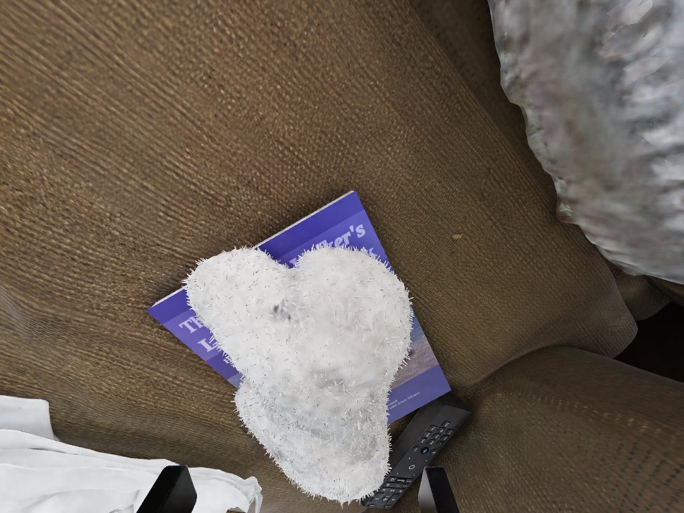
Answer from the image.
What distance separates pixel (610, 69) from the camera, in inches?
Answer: 3.8 inches
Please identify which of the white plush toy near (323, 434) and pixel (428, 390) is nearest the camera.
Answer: the white plush toy near (323, 434)
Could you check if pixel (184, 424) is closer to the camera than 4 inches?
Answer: no
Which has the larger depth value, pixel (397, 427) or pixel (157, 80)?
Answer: pixel (397, 427)
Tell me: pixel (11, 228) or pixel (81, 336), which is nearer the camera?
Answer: pixel (11, 228)
